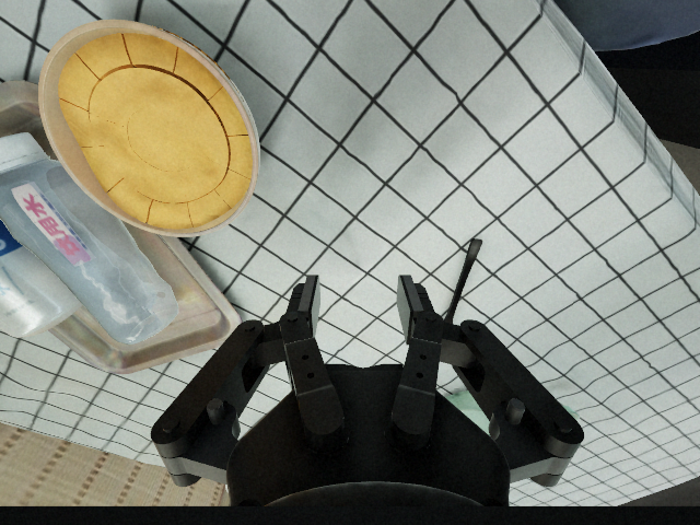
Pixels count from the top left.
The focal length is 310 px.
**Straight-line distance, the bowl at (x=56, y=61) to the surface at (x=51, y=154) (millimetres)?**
104 mm.

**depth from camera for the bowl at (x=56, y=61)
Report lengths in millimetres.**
158 mm.

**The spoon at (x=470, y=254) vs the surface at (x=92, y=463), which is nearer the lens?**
The spoon at (x=470, y=254).

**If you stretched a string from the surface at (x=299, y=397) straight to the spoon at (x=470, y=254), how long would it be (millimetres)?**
227 mm.

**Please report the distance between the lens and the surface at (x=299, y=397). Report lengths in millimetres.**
100 mm.

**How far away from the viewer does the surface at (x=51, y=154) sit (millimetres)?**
231 mm.

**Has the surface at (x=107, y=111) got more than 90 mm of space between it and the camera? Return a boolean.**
True

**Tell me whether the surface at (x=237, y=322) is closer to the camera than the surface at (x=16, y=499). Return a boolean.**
True

